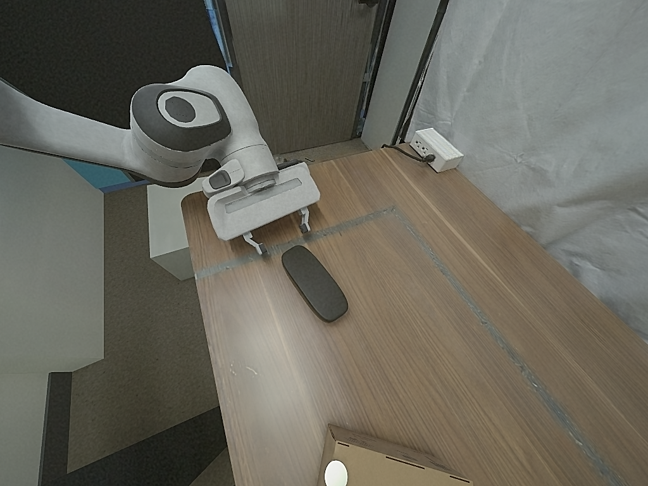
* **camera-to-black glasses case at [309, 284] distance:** 37cm
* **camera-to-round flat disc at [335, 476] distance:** 22cm
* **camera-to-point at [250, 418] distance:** 30cm
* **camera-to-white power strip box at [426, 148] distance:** 61cm
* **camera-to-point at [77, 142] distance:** 29cm
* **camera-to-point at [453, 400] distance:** 33cm
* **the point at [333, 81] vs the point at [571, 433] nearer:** The point at [571, 433]
